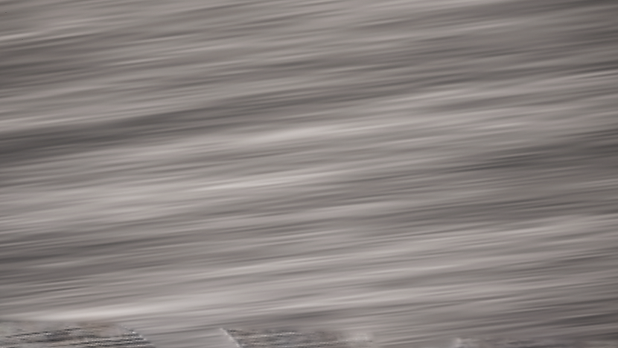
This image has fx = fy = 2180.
> How long would a straight line from the point at 422,325 to the point at 218,20 be? Report lengths in metres. Round it. Return JSON.
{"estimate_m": 0.19}
> How far apart, point to point, are the point at 18,244 and the point at 257,139? Report lengths in metres. Round it. Return JSON.
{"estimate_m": 0.12}
> What's the distance from my viewpoint to the point at 18,244? Report lengths in metres. Round it. Return JSON.
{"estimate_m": 0.89}
> Can you tell how far the point at 252,63 is from the camera? Report lengths in metres. Round it. Return JSON.
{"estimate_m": 0.81}
> So is the point at 257,139 further from the camera than 0.3 metres, would you say? Return JSON.
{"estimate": true}
> the point at 565,5 vs the point at 422,325, which is further away
Return JSON.
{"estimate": "point at 422,325"}
